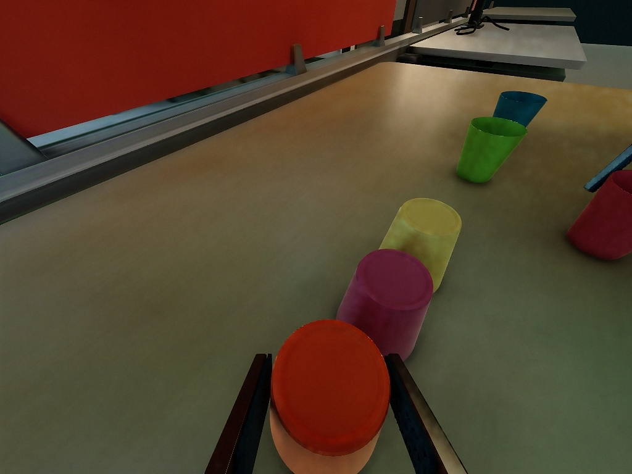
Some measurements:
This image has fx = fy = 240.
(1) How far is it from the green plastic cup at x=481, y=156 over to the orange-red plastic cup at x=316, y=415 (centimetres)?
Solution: 41.4
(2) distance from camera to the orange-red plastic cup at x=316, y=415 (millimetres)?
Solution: 97
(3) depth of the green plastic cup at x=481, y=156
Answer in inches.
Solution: 14.2
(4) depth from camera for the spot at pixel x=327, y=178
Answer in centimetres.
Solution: 41.0
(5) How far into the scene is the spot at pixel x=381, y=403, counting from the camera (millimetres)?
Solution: 99
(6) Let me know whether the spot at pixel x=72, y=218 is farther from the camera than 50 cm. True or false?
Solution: False.
